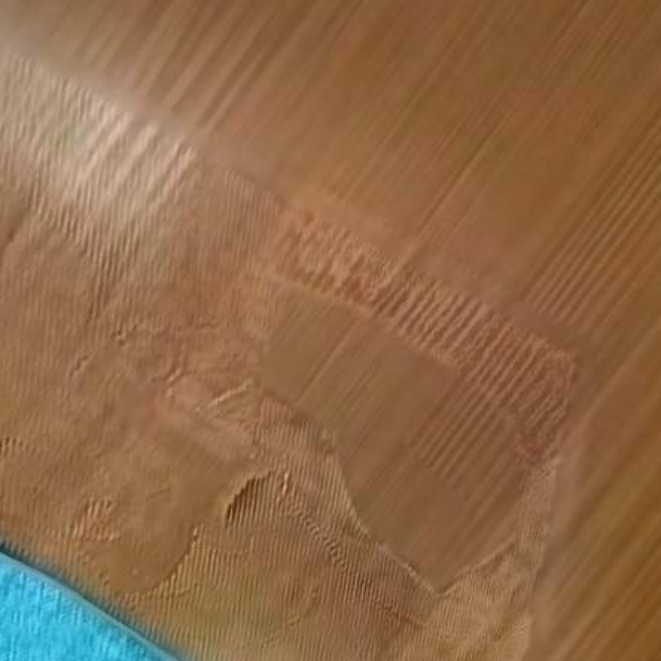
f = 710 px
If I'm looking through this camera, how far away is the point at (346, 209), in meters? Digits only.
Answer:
0.234
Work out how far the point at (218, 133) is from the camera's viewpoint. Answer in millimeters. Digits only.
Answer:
230
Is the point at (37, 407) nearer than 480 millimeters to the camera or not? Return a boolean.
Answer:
True
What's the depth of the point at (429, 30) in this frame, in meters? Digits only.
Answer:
0.241
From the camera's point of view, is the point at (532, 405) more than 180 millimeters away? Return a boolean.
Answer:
True
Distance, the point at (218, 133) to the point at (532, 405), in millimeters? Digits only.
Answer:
131
